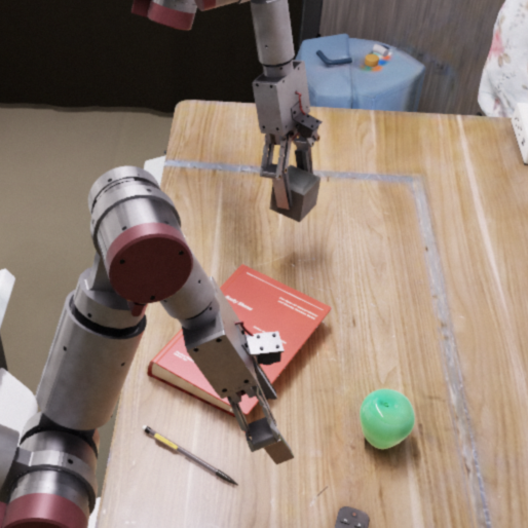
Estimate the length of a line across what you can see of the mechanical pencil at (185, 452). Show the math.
Real span ≈ 15.0 cm
Edge pixels: (142, 426), (238, 485)
Apparent span = √((238 − 142)² + (485 − 426)²) = 113 px
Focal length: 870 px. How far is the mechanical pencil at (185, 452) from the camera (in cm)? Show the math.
Distance = focal length × real span / apparent span = 870 × 15.0 / 113 = 115.5 cm
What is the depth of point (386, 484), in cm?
110.7
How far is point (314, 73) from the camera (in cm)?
274.5
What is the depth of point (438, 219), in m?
1.490
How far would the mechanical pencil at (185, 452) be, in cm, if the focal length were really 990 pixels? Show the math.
Distance = focal length × real span / apparent span = 990 × 15.0 / 113 = 131.4 cm
